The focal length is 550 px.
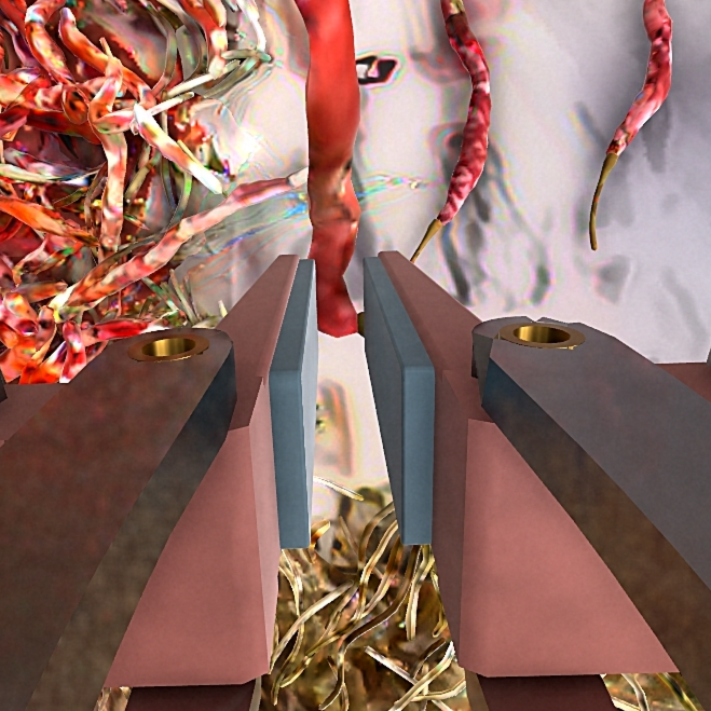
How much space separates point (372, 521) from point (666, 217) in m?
0.16

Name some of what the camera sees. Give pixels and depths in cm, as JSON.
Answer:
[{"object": "chili", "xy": [253, 192], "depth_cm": 20.2}]

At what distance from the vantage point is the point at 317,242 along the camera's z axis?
10.6 centimetres

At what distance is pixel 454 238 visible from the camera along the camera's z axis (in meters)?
0.22

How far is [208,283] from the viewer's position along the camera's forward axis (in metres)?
0.23

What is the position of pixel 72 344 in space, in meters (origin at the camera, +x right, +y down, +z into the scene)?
(-0.112, -0.005, 0.213)

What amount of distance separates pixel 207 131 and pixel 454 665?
9.18 inches

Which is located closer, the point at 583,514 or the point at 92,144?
the point at 583,514

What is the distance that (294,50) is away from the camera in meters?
0.21

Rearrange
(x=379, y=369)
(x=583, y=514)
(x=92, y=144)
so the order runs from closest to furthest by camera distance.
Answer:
(x=583, y=514)
(x=379, y=369)
(x=92, y=144)

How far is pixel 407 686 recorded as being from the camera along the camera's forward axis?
0.23 m

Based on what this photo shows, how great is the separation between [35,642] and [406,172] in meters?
0.22

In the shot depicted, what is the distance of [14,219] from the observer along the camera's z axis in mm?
213

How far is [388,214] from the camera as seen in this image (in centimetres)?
21.9

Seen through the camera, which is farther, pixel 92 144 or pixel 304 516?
pixel 92 144

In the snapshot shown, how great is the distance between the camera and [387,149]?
8.50 inches

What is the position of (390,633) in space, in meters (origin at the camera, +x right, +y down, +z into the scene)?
(0.013, 0.108, 0.228)

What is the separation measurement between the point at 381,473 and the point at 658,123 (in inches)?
6.74
